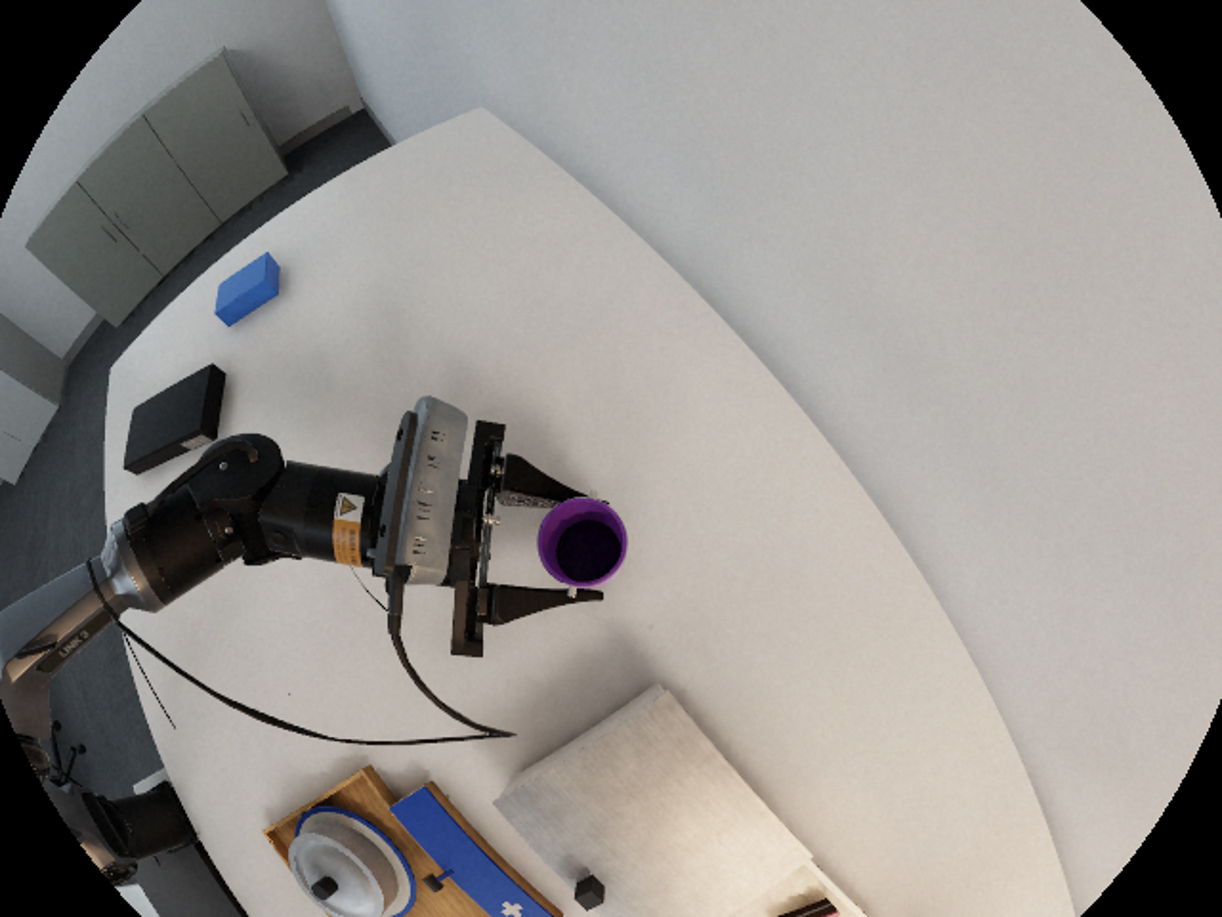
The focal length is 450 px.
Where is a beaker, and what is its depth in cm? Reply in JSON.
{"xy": [579, 535], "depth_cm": 30.4}
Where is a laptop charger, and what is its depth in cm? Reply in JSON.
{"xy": [155, 428], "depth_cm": 34.8}
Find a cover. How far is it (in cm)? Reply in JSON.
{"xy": [337, 868], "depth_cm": 19.9}
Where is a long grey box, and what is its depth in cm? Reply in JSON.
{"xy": [625, 780], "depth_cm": 23.8}
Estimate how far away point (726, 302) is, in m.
0.389
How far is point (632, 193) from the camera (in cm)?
40.6
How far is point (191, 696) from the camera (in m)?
0.279
